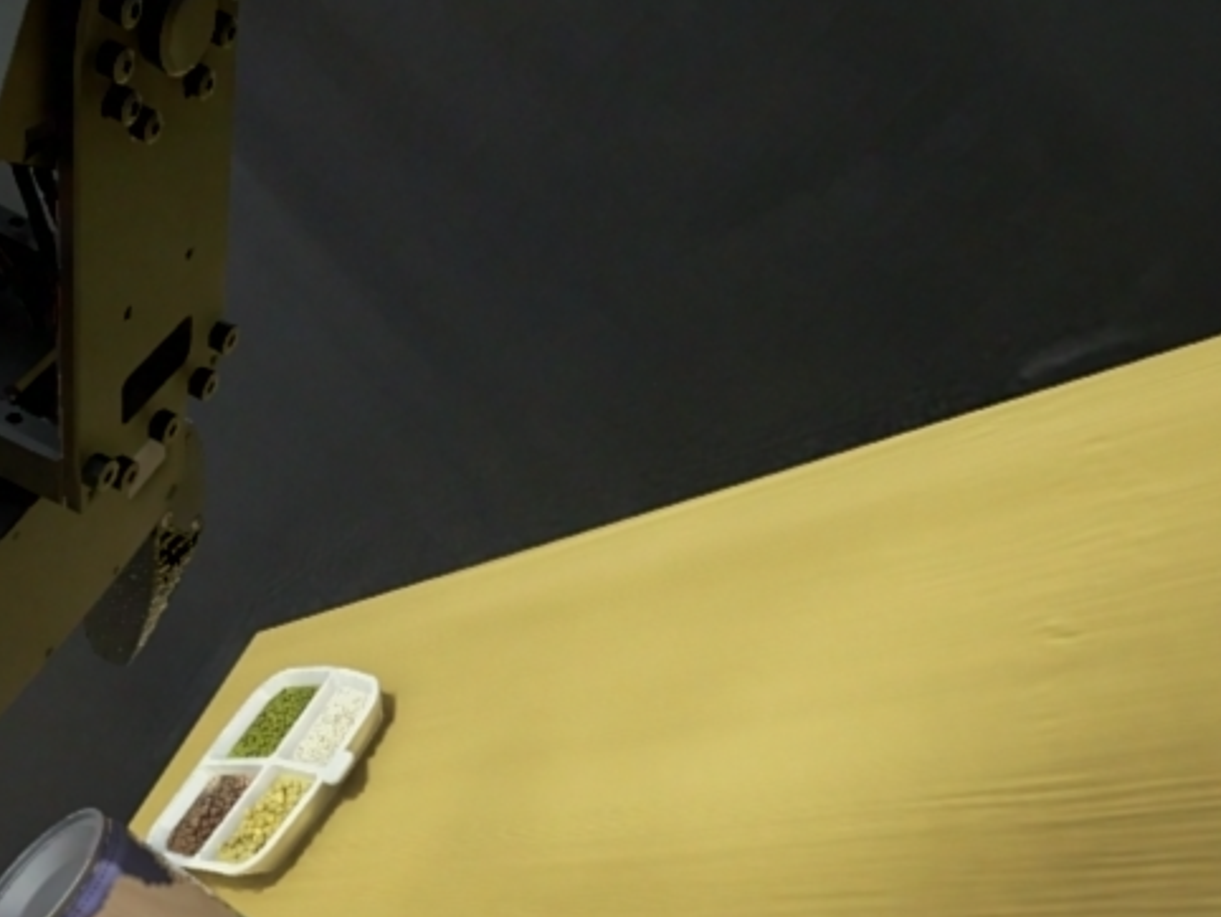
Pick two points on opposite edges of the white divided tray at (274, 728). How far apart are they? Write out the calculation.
Actual size: about 16.0 cm
Edge pixels: (200, 868), (349, 669)
Apparent size = sqrt((349 - 200)^2 + (868 - 669)^2) = 249 px
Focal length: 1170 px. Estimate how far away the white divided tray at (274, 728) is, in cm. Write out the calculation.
Distance from the camera = focal length * actual size / apparent size = 1170 * 16.0 / 249 = 75.2 cm
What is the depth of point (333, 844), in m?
0.698
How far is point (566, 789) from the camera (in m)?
0.595
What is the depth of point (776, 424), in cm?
133.0
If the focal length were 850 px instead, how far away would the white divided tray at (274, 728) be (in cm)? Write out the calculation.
Distance from the camera = focal length * actual size / apparent size = 850 * 16.0 / 249 = 54.6 cm
